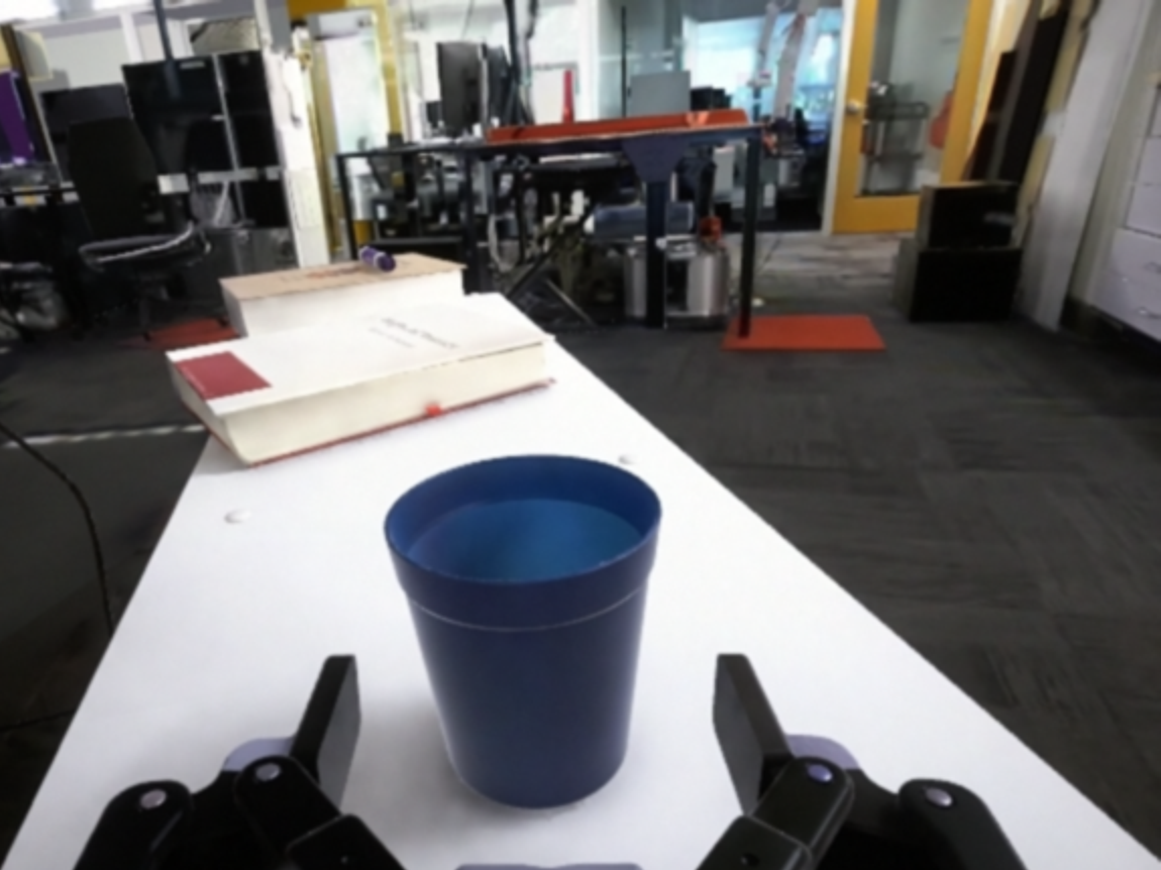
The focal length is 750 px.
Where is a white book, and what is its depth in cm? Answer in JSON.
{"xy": [299, 396], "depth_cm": 46.7}
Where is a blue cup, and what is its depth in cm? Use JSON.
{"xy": [564, 606], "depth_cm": 17.6}
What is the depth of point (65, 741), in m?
0.254
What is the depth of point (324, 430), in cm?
49.2
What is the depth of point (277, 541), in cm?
37.8
